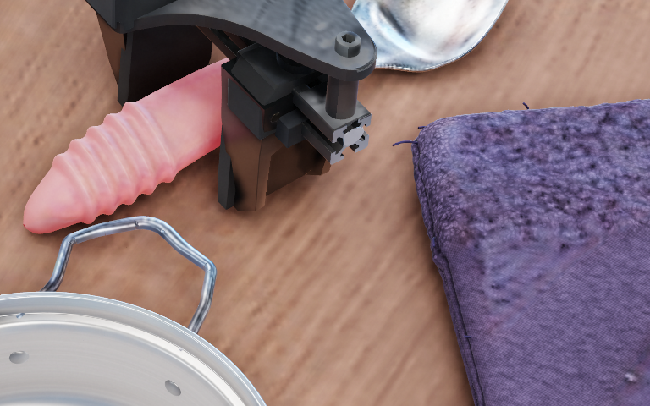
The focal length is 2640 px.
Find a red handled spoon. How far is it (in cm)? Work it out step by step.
Pixel: (119, 145)
Opposite edges: (109, 114), (154, 190)
Apparent span = sqrt((154 - 109)^2 + (190 - 114)^2) = 88 px
Real span ≈ 2.0 cm
Depth = focal length * real span / apparent span = 2640 * 2.0 / 88 = 60.0 cm
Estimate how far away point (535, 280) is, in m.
0.566
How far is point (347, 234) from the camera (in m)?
0.592
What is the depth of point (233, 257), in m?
0.586
